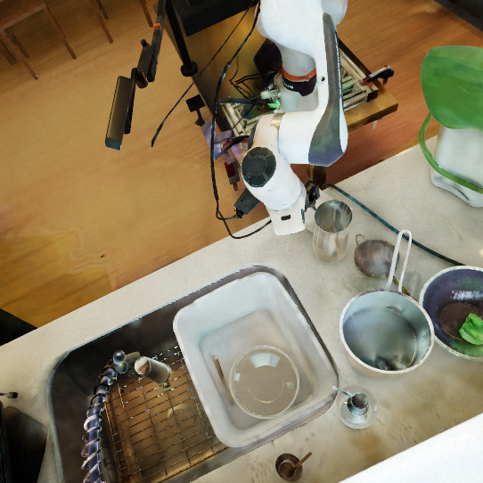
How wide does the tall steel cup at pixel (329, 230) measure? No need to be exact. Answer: Width-wise, the tall steel cup at pixel (329, 230) comes in at 7cm.
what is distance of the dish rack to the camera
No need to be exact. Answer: The depth at the dish rack is 84cm.
